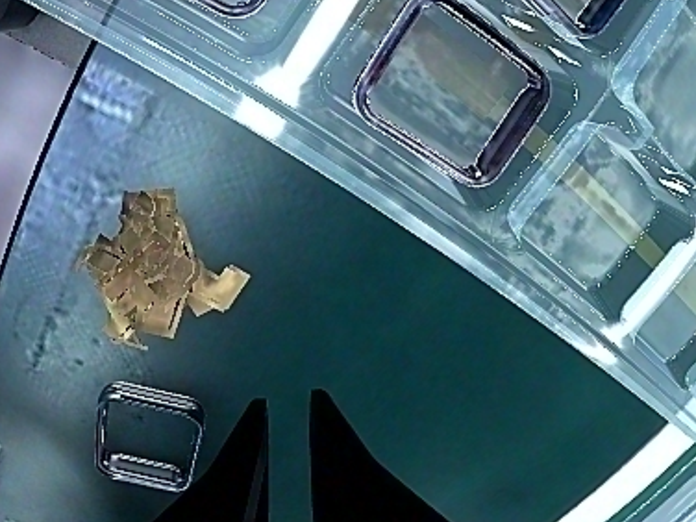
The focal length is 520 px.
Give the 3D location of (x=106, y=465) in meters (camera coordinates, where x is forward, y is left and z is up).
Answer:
(0.193, 0.100, -0.087)

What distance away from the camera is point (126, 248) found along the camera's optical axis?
0.152 meters

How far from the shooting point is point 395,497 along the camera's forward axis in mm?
65

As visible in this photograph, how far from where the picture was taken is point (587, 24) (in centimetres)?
13.4

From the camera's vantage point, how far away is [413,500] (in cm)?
6.4

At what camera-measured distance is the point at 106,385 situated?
179 mm

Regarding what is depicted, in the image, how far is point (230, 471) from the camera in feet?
0.248

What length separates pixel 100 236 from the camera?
0.153 metres

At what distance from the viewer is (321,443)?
0.270 feet

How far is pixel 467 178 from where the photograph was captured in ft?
0.488
